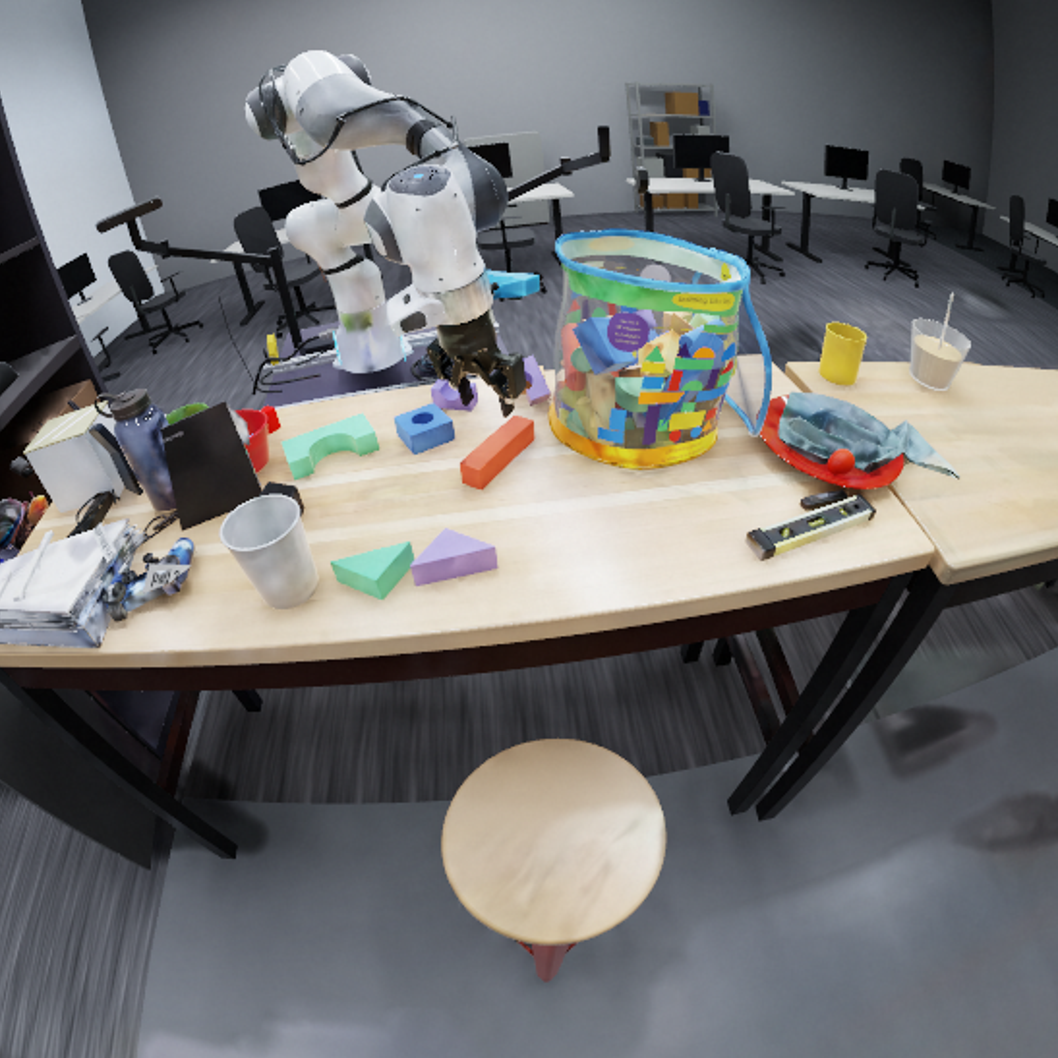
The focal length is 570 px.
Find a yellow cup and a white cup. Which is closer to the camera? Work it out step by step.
Yellow cup: pixel (850, 345), depth ≈ 86.8 cm
White cup: pixel (265, 529), depth ≈ 70.8 cm
Compare the depths: 70.8 < 86.8
Closer: white cup
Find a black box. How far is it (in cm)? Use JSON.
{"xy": [207, 478], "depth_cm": 82.1}
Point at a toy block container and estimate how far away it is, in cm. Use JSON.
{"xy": [683, 302], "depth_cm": 64.9}
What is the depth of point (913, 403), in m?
0.858
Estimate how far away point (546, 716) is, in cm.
162.3
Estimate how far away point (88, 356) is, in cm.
147.6
